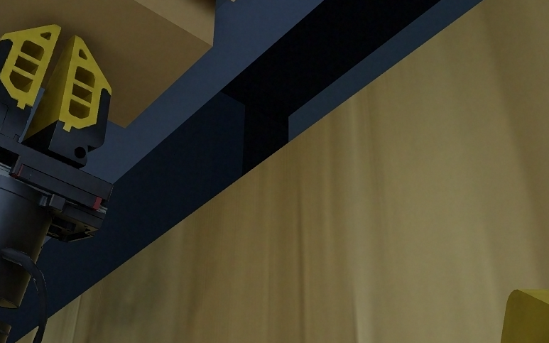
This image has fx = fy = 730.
Prompt: Length of the straight line joining pixel (241,291) and pixel (488,291)?
[A] 8.7 inches [B] 5.9 inches
Response: [B] 5.9 inches

Prompt: Tell me how far it is between pixel (16,48) and pixel (514,106).
[A] 35.2 inches [B] 18.0 inches [C] 9.2 inches
Response: [C] 9.2 inches

Prompt: Which is the closer of the two, pixel (322,317) or pixel (488,291)?
[A] pixel (322,317) [B] pixel (488,291)
Response: [B] pixel (488,291)

